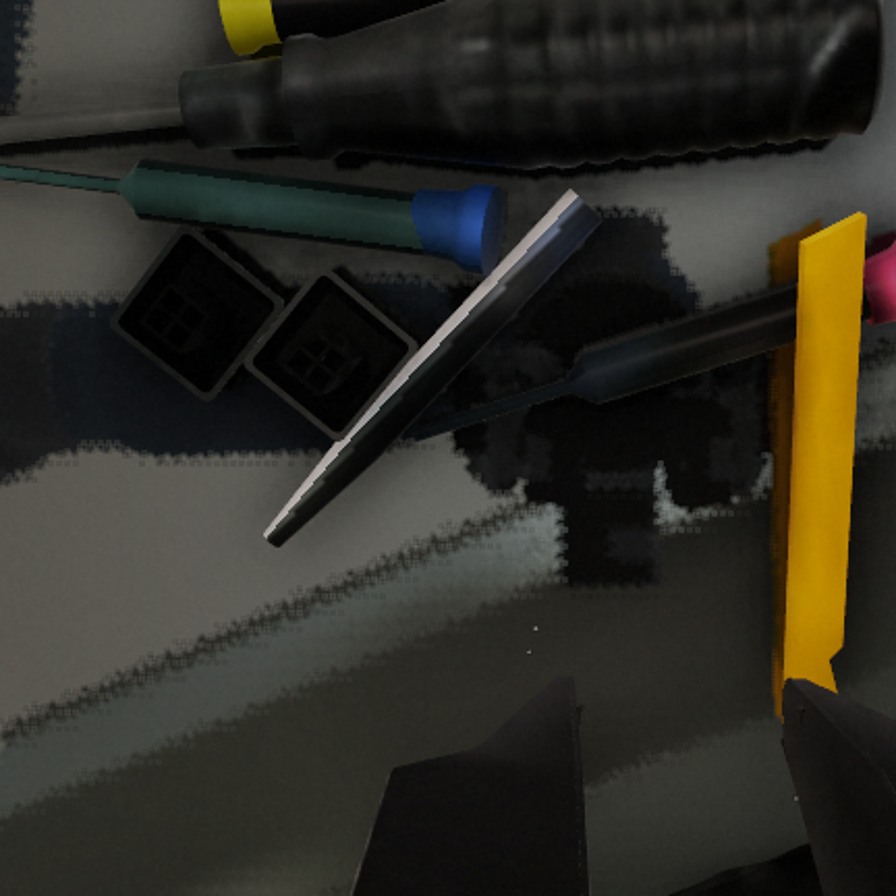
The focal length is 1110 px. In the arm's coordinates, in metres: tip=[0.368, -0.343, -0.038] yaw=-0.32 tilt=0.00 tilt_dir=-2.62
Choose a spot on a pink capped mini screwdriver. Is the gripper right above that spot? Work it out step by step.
Pink capped mini screwdriver: pixel (747, 330)
Spot straight below the gripper: (651, 569)
Error right in the image ≈ 0.012 m
Error up in the image ≈ 0.034 m
Image right, in the arm's axes = (cos(yaw), sin(yaw)) = (cos(-0.32), sin(-0.32)) = (0.949, -0.315)
Image up, in the arm's axes = (-sin(yaw), cos(yaw)) = (0.315, 0.949)
Move = error right · image right + error up · image up = 0.012 · (0.949, -0.315) + 0.034 · (0.315, 0.949) = (0.022, 0.028) m
Target = tip + move = (0.368, -0.343) + (0.022, 0.028) = (0.390, -0.315) m
Length of the move = √(0.022² + 0.028²) = 0.036 m
Lined up (within 0.02 m)? 0.036 ≥ 0.02, so no
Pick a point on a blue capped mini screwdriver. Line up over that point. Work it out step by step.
Blue capped mini screwdriver: pixel (295, 210)
Spot straight below the gripper: (651, 569)
Error right in the image ≈ -0.046 m
Error up in the image ≈ 0.050 m
Image right, in the arm's axes = (cos(yaw), sin(yaw)) = (cos(-0.32), sin(-0.32)) = (0.949, -0.315)
Image up, in the arm's axes = (-sin(yaw), cos(yaw)) = (0.315, 0.949)
Move = error right · image right + error up · image up = -0.046 · (0.949, -0.315) + 0.050 · (0.315, 0.949) = (-0.028, 0.062) m
Target = tip + move = (0.368, -0.343) + (-0.028, 0.062) = (0.340, -0.281) m
Length of the move = √((-0.028)² + 0.062²) = 0.068 m
Lined up already (within 0.02 m)? 0.068 ≥ 0.02, so no
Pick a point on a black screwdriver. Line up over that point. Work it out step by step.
Black screwdriver: pixel (370, 79)
Spot straight below the gripper: (651, 569)
Error right in the image ≈ -0.035 m
Error up in the image ≈ 0.064 m
Image right, in the arm's axes = (cos(yaw), sin(yaw)) = (cos(-0.32), sin(-0.32)) = (0.949, -0.315)
Image up, in the arm's axes = (-sin(yaw), cos(yaw)) = (0.315, 0.949)
Move = error right · image right + error up · image up = -0.035 · (0.949, -0.315) + 0.064 · (0.315, 0.949) = (-0.013, 0.072) m
Target = tip + move = (0.368, -0.343) + (-0.013, 0.072) = (0.355, -0.271) m
Length of the move = √((-0.013)² + 0.072²) = 0.073 m
Lined up already (within 0.02 m)? 0.073 ≥ 0.02, so no
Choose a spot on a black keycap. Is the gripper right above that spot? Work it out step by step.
Black keycap: pixel (330, 370)
Spot straight below the gripper: (651, 569)
Error right in the image ≈ -0.041 m
Error up in the image ≈ 0.029 m
Image right, in the arm's axes = (cos(yaw), sin(yaw)) = (cos(-0.32), sin(-0.32)) = (0.949, -0.315)
Image up, in the arm's axes = (-sin(yaw), cos(yaw)) = (0.315, 0.949)
Move = error right · image right + error up · image up = -0.041 · (0.949, -0.315) + 0.029 · (0.315, 0.949) = (-0.030, 0.040) m
Target = tip + move = (0.368, -0.343) + (-0.030, 0.040) = (0.338, -0.303) m
Length of the move = √((-0.030)² + 0.040²) = 0.050 m
Lined up (within 0.02 m)? 0.050 ≥ 0.02, so no
